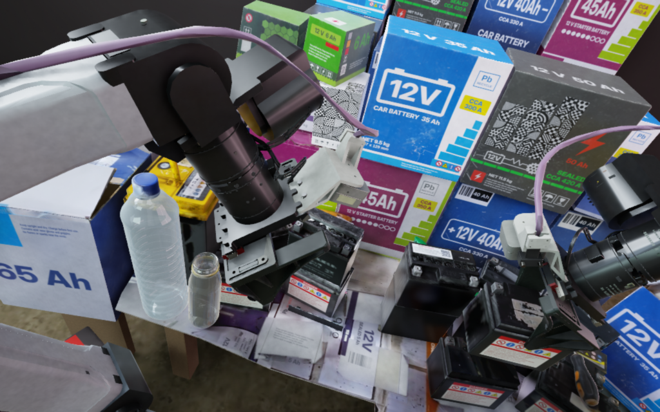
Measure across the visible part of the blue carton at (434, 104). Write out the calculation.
Actual span ≈ 25.0 cm
Opposite edges: (417, 172), (453, 30)
Span in the image = √((453 - 417)² + (172 - 30)²) = 146 px
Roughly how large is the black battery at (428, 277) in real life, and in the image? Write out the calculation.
Actual span ≈ 13.8 cm
Opposite edges: (395, 271), (480, 288)
Span in the image = √((480 - 395)² + (288 - 271)²) = 87 px
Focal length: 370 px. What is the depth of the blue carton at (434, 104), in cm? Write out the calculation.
Distance from the camera = focal length · actual span / span in the image = 370 · 25.0 / 146 = 63.4 cm
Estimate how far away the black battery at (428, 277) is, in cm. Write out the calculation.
Distance from the camera = focal length · actual span / span in the image = 370 · 13.8 / 87 = 58.7 cm
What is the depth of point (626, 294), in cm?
142.0
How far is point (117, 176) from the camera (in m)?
0.620
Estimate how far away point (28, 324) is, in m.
0.923
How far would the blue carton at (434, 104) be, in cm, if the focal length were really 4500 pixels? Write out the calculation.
Distance from the camera = focal length · actual span / span in the image = 4500 · 25.0 / 146 = 770.5 cm
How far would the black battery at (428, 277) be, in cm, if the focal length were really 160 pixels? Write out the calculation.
Distance from the camera = focal length · actual span / span in the image = 160 · 13.8 / 87 = 25.4 cm
